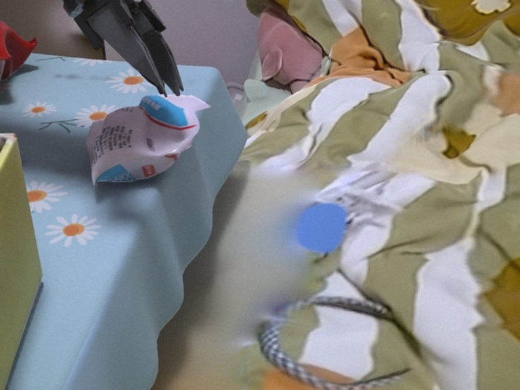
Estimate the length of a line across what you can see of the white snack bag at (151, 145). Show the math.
Actual size: about 7.3 cm
Edge pixels: (133, 106), (164, 171)
Size in pixels = sqrt((164 - 133)^2 + (171 - 106)^2) = 72 px
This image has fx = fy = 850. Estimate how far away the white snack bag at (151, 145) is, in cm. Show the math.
Distance from the camera = focal length * actual size / size in pixels = 850 * 7.3 / 72 = 86.2 cm
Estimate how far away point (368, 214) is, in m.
1.038
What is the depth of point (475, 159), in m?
1.179
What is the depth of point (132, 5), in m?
0.796
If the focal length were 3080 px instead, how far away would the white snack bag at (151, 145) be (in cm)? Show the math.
Distance from the camera = focal length * actual size / size in pixels = 3080 * 7.3 / 72 = 312.3 cm
